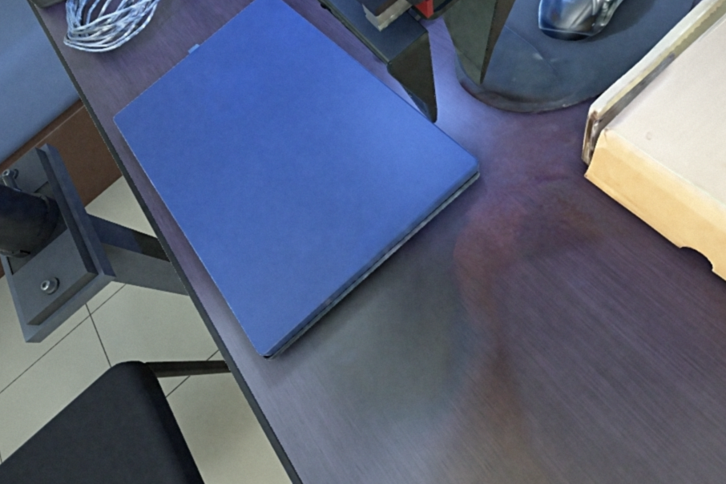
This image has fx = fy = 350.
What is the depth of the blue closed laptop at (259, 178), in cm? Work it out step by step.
Real span: about 22.9 cm
Endpoints: (189, 242), (375, 76)
Span in pixels = sqrt((375 - 189)^2 + (242 - 76)^2) = 249 px
Depth = focal length * real span / span in pixels = 350 * 22.9 / 249 = 32.2 cm
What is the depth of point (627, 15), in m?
0.315
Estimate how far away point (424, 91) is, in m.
0.176
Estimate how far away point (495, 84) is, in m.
0.312
